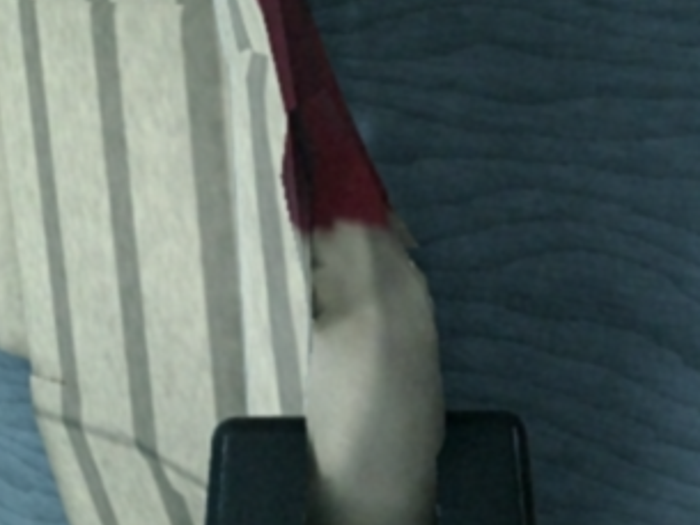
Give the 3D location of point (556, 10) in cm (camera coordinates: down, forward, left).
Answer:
(-3.0, 16.2, -2.4)

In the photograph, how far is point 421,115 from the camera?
0.595 ft

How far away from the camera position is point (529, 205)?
17.4cm

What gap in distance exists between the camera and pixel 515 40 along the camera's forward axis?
0.549ft

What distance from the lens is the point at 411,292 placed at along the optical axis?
0.11 meters

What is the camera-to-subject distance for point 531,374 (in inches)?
7.16

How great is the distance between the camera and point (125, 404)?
22.6 centimetres

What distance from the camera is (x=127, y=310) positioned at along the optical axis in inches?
8.56

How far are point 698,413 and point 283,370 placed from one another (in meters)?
0.05

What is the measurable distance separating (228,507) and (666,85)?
0.08 metres

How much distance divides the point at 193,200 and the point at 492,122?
0.04m

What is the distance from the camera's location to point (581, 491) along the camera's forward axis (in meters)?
0.18

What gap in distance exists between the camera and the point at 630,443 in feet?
0.57

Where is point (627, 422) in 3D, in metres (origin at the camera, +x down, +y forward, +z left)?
(0.020, 0.173, -0.035)

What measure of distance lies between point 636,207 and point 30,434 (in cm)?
15.4

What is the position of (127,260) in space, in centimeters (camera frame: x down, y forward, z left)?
(0.0, 21.4, 3.4)
